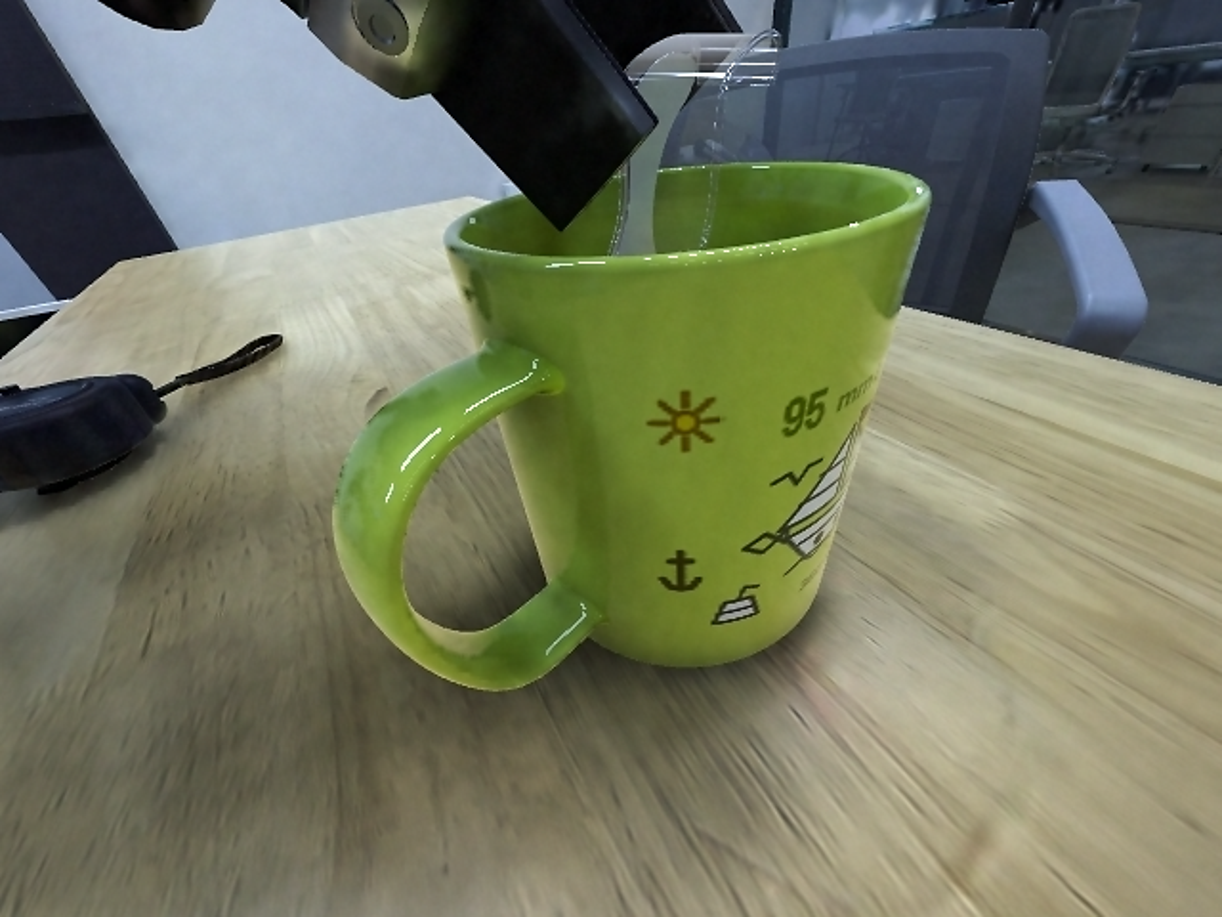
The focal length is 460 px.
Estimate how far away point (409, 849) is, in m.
0.090
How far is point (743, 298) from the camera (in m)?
0.057
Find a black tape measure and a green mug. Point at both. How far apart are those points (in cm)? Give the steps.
Black tape measure: at (88, 409), depth ≈ 19.2 cm
Green mug: at (652, 365), depth ≈ 6.3 cm
Offset in the image plane ≈ 22.2 cm
Depth offset = 19.2 - 6.3 = 12.9 cm
Total distance = √(offset in the image plane² + depth offset²) = √(22.2² + 12.9²) = 25.7 cm
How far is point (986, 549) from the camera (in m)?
0.132
